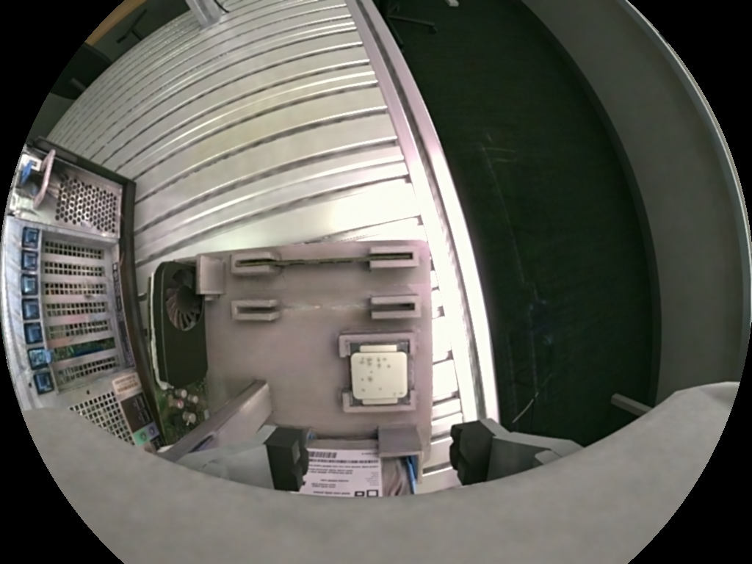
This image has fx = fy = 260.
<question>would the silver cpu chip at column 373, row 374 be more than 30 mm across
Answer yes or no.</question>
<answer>yes</answer>
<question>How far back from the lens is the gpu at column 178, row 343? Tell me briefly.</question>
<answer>About 144 mm.</answer>
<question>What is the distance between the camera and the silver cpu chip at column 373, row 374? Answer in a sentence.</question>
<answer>It's 192 mm away.</answer>
